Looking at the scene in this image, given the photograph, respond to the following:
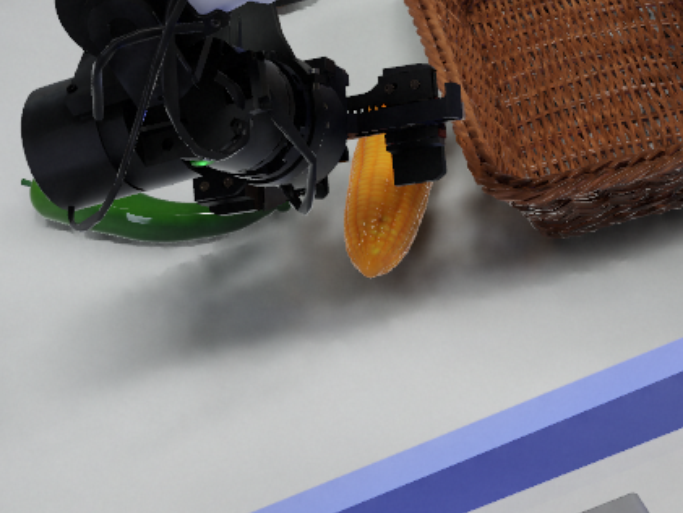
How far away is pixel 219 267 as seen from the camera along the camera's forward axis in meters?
1.05

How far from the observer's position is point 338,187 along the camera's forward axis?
3.550 ft

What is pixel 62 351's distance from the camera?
1.02 meters

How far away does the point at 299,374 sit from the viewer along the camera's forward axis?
3.202 feet

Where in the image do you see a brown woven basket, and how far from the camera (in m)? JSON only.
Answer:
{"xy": [567, 195], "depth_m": 0.949}

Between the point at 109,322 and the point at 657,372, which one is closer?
the point at 657,372

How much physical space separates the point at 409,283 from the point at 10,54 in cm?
38.6

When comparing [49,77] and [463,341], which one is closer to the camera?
[463,341]

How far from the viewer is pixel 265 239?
1.06 meters

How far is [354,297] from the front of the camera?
3.315ft

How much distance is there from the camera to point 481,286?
3.274 feet

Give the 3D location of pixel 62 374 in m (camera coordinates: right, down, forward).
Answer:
(-0.151, 0.064, 1.011)

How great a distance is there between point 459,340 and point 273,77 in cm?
19.7

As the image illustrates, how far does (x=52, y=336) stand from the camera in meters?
1.03

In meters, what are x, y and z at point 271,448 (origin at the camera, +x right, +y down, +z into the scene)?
(-0.035, 0.097, 0.941)

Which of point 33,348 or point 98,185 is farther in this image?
point 33,348

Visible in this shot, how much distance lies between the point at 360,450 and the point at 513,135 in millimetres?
247

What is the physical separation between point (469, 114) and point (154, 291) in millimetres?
203
